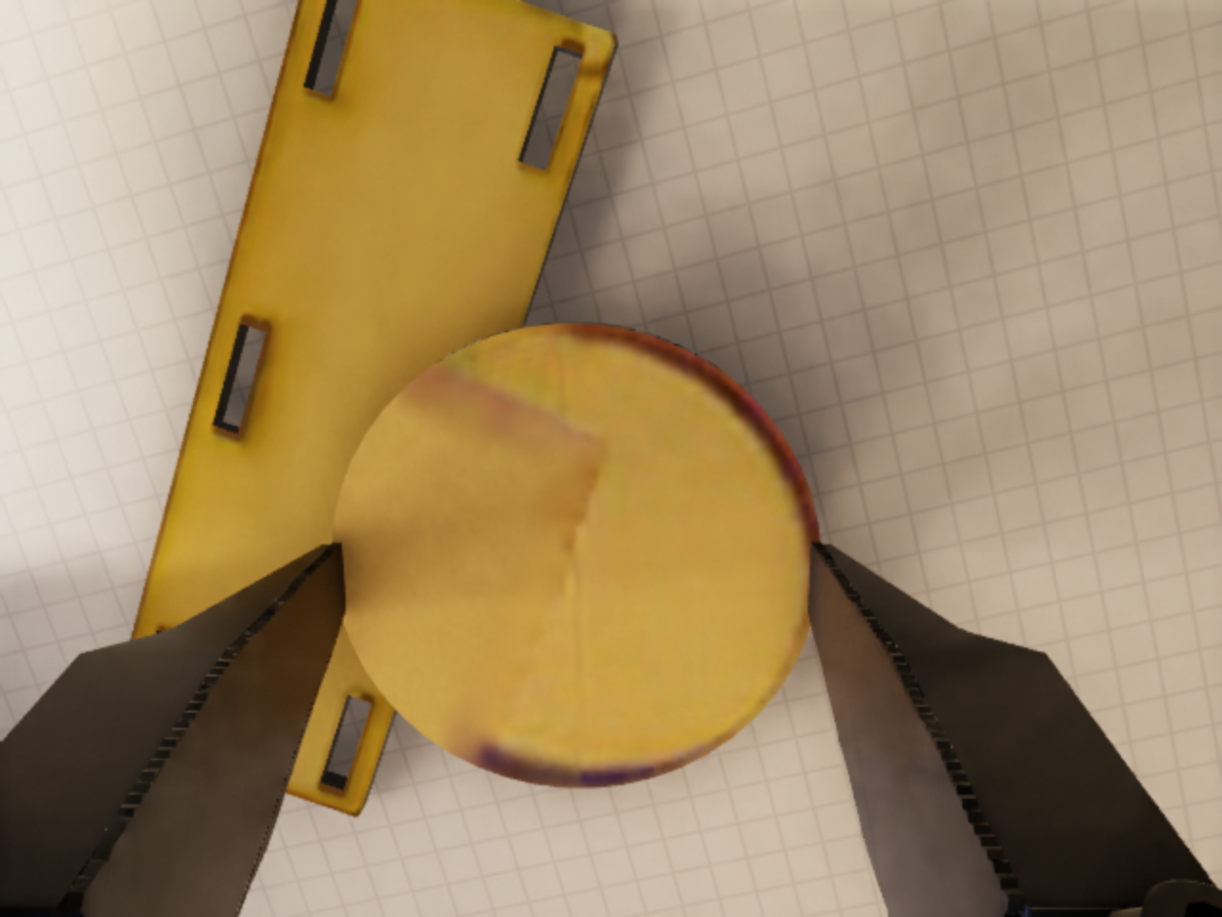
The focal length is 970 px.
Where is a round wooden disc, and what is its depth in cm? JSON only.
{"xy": [522, 514], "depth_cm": 11.1}
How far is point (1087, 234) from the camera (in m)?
0.112
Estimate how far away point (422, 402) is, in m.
0.108
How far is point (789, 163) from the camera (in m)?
0.113
